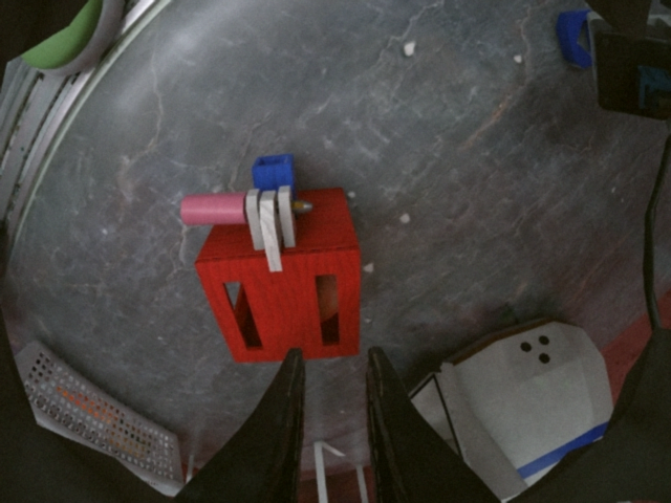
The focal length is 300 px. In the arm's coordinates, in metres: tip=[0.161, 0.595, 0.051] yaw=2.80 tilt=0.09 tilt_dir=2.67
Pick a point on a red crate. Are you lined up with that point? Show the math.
Red crate: at (262, 308)
Where the gripper would land: (323, 244)
Gap right in the image ≈ -0.032 m
Gap up in the image ≈ -0.017 m
Image right, in the arm's axes = (cos(yaw), sin(yaw)) = (cos(2.80), sin(2.80)) = (-0.942, 0.335)
Image up, in the arm's axes = (-sin(yaw), cos(yaw)) = (-0.335, -0.942)
Move = gap right * image right + gap up * image up = -0.032 * (-0.942, 0.335) + (-0.017) * (-0.335, -0.942) = (0.036, 0.005) m
Goal = tip + move = (0.161, 0.595) + (0.036, 0.005) = (0.197, 0.600) m
Length of the move = sqrt(0.036^2 + 0.005^2) = 0.036 m
Lined up (within 0.02 m)? 0.036 >= 0.02, so no
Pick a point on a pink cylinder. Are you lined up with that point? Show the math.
Pink cylinder: at (212, 206)
Where the gripper would land: (323, 244)
Gap right in the image ≈ -0.049 m
Gap up in the image ≈ 0.036 m
Image right, in the arm's axes = (cos(yaw), sin(yaw)) = (cos(2.80), sin(2.80)) = (-0.942, 0.335)
Image up, in the arm's axes = (-sin(yaw), cos(yaw)) = (-0.335, -0.942)
Move = gap right * image right + gap up * image up = -0.049 * (-0.942, 0.335) + 0.036 * (-0.335, -0.942) = (0.034, -0.050) m
Goal = tip + move = (0.161, 0.595) + (0.034, -0.050) = (0.195, 0.545) m
Length of the move = sqrt(0.034^2 + (-0.050)^2) = 0.060 m
Lined up (within 0.02 m)? 0.060 >= 0.02, so no
